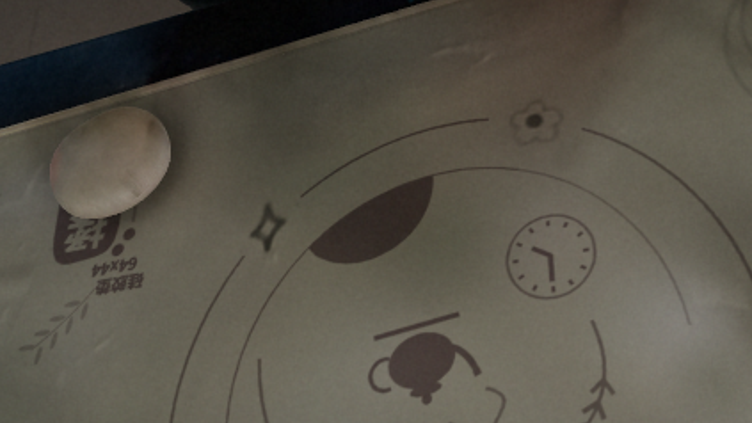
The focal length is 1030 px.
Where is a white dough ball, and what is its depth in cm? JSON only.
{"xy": [123, 166], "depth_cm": 51.0}
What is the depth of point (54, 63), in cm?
62.1
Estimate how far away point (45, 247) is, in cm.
53.4
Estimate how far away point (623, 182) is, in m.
0.45
